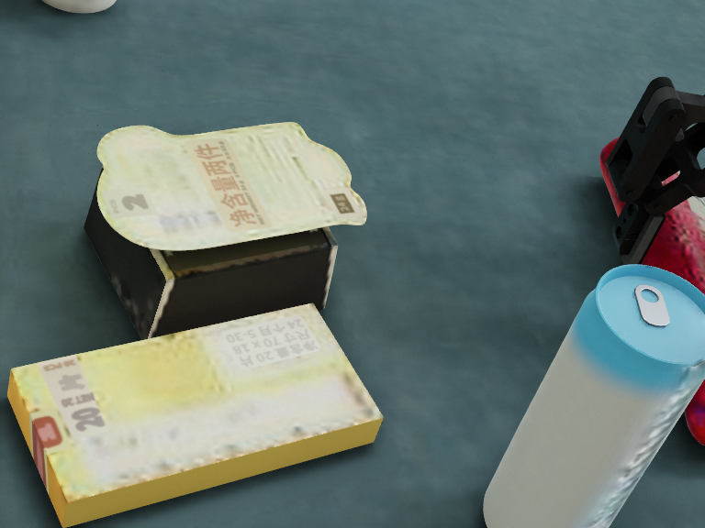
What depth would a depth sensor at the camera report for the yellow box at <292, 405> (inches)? 24.5 inches
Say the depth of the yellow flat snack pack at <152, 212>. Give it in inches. 24.7 inches
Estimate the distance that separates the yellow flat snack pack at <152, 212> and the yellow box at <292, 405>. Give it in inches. 4.2 inches
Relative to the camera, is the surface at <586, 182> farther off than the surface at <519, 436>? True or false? true
